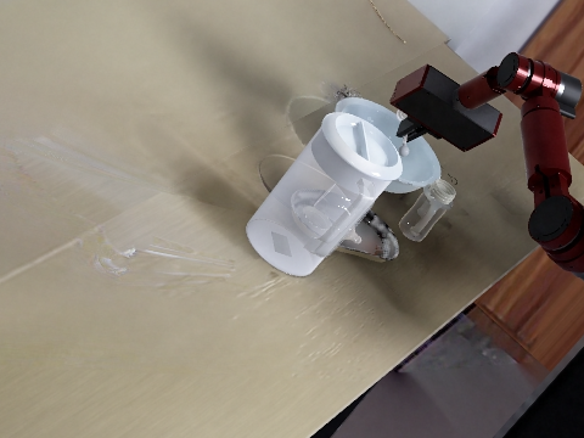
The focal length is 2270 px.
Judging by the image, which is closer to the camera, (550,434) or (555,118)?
(555,118)

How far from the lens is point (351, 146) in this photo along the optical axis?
10.513 ft

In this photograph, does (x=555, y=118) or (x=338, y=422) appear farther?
(x=338, y=422)

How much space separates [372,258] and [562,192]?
1.173 ft

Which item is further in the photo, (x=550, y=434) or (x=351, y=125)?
(x=550, y=434)

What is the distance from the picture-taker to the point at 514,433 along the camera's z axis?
3663 millimetres

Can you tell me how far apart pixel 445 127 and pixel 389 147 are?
0.848 ft

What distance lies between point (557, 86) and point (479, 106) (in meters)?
0.159

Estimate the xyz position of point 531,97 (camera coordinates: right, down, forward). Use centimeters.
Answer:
(35.3, -17.9, 335.1)

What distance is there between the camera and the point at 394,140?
371.5cm

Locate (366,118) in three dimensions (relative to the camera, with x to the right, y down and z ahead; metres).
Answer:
(0.122, -0.163, 3.700)

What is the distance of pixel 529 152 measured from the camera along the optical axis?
325.9cm

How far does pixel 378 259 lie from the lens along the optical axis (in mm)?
3439

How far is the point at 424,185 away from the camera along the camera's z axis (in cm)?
358.7

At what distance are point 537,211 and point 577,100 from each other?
232 mm

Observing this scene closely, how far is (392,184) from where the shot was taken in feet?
11.726

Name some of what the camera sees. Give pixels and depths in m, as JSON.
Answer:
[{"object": "pitcher lid", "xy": [370, 147], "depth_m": 3.236}, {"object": "white pitcher", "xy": [288, 231], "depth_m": 3.235}, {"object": "baby bottle", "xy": [438, 192], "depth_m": 3.518}]

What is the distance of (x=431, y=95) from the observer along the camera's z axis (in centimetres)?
342.8
